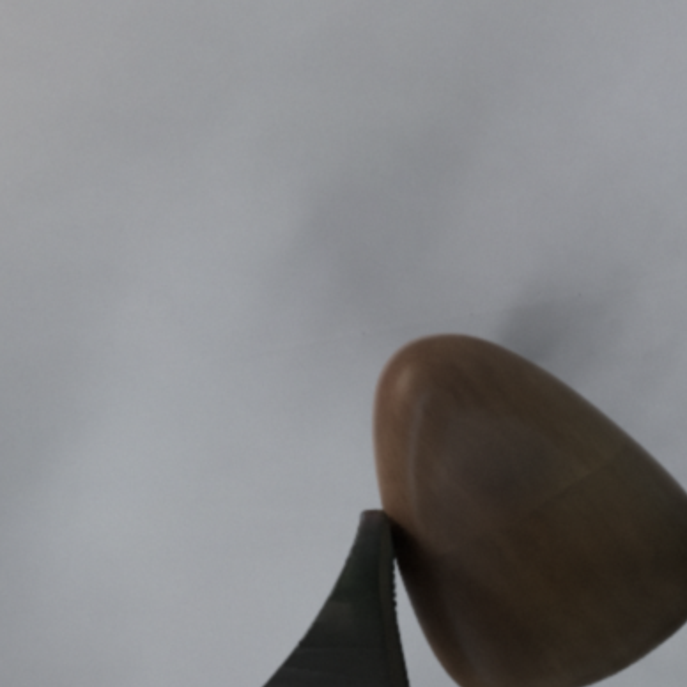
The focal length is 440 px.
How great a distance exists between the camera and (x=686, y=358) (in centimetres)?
19.7

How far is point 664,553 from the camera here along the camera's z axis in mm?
94

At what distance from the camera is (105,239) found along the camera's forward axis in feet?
0.690

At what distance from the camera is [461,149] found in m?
0.202

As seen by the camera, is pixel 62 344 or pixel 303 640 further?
pixel 62 344

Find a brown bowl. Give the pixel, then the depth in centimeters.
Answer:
[571, 588], 9.5 centimeters

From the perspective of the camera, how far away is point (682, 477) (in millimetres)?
198

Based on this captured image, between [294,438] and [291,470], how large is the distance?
0.016m

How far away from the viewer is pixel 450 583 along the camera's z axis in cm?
9.7

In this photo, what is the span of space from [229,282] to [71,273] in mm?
74

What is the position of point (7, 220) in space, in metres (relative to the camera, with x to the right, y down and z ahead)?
(-0.155, -0.055, 0.213)

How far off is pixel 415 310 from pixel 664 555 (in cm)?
13.2

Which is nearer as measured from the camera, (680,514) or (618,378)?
(680,514)

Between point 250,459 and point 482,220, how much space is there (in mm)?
154

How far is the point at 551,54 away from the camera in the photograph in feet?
0.656

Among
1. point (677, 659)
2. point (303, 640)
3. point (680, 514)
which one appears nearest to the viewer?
point (303, 640)

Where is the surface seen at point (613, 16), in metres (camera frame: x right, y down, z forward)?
(0.115, -0.137, 0.199)

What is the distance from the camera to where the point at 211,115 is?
0.681 feet
